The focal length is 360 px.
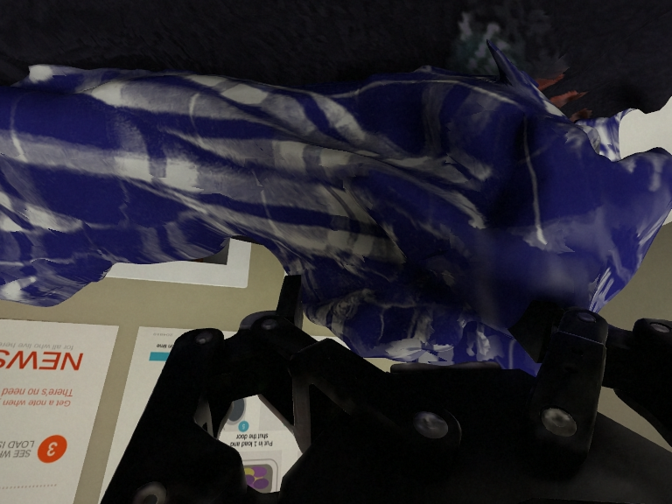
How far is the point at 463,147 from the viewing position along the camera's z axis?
0.393 ft

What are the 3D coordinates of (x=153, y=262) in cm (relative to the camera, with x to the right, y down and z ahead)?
(-7.9, 0.4, 15.7)

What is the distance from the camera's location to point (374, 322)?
16.8cm

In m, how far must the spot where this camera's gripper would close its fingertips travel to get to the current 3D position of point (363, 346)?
0.03

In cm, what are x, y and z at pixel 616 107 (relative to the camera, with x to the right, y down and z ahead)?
(17.4, -9.0, 22.3)

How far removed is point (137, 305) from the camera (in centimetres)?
62.4

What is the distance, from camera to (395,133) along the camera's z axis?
126 mm

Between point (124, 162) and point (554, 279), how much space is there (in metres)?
0.14

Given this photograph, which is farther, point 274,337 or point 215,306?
point 215,306

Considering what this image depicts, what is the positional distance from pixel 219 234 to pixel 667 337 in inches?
6.10

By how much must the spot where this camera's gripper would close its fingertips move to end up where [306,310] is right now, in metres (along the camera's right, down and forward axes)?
(-0.042, 0.016, 0.015)

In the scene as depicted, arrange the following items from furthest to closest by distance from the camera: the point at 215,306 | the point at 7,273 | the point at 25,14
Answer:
the point at 215,306 → the point at 7,273 → the point at 25,14

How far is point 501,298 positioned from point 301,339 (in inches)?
3.12

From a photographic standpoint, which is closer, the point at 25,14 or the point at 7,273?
the point at 25,14

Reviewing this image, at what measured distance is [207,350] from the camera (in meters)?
0.10

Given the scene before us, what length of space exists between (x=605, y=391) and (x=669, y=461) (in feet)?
2.56

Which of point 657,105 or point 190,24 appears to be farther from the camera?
point 657,105

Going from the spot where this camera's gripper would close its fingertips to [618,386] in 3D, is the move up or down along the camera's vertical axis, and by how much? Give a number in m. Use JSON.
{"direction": "down", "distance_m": 0.028}

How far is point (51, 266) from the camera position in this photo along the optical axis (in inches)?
6.07

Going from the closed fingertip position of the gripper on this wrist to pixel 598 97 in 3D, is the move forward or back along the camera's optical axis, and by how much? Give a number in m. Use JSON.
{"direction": "forward", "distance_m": 0.036}

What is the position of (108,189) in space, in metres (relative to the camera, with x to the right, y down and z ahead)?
(-0.074, -0.020, 0.117)

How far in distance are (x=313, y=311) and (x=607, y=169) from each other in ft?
0.43

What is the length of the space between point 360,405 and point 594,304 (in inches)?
5.69

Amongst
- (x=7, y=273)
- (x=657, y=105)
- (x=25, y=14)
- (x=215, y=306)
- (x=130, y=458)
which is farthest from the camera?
(x=215, y=306)

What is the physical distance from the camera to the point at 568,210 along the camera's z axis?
11.3 cm

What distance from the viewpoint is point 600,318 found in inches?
4.44

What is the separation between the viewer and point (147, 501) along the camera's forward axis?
0.198ft
